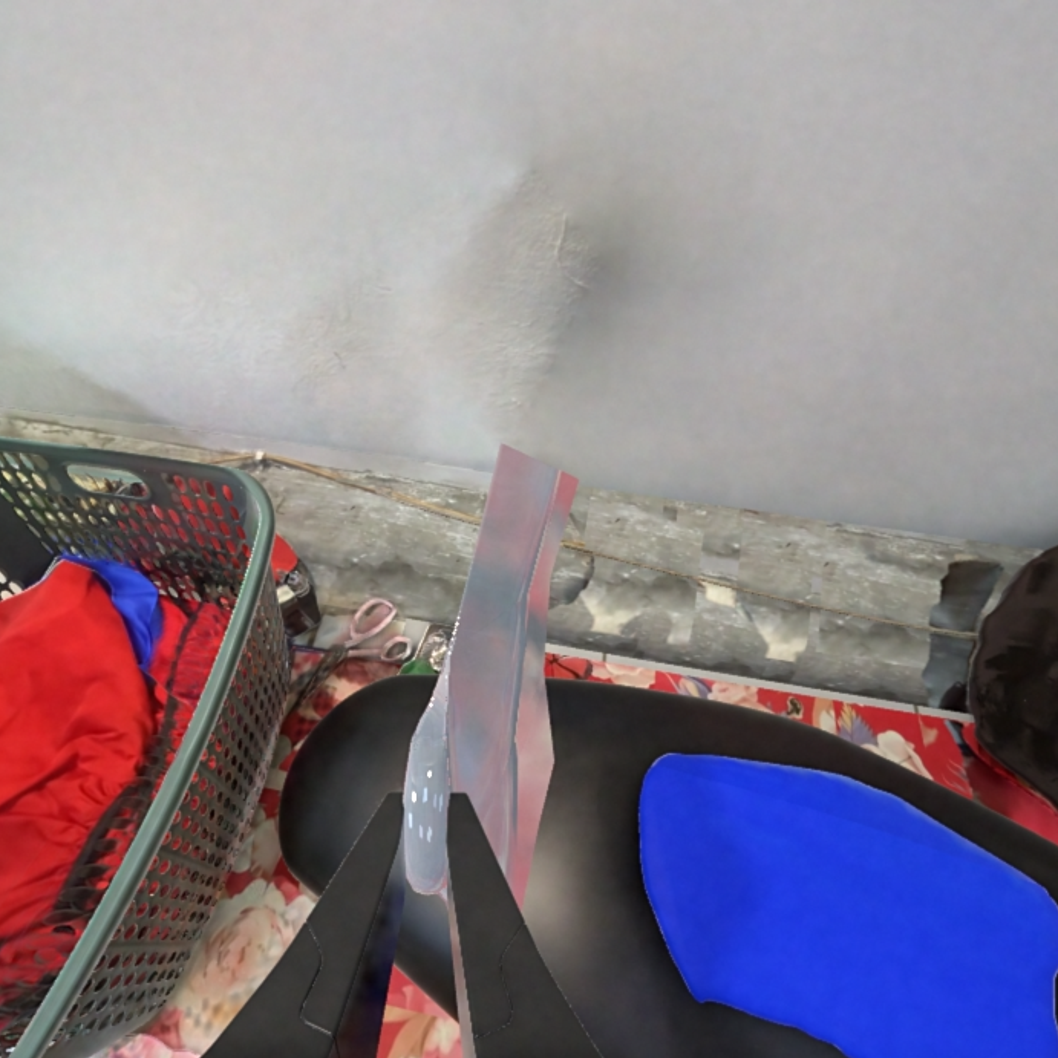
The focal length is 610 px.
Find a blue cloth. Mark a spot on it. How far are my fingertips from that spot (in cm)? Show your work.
Where the fingertips would meet: at (423, 809), depth ≈ 13.1 cm
Blue cloth: at (893, 965), depth ≈ 38.4 cm
Ahead = object depth - fingertip depth = 38.4 - 13.1 = 25.3 cm
Right of the fingertips ≈ 27.8 cm
Down from the fingertips ≈ 19.0 cm
Distance = √(ahead² + right² + down²) = √(25.3² + 27.8² + 19.0²) = 42.1 cm
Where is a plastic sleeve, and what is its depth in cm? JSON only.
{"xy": [470, 731], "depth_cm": 16.2}
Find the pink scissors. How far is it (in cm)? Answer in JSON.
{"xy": [331, 666], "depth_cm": 81.5}
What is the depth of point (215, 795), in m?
0.56
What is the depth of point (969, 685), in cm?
75.5
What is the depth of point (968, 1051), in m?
0.36
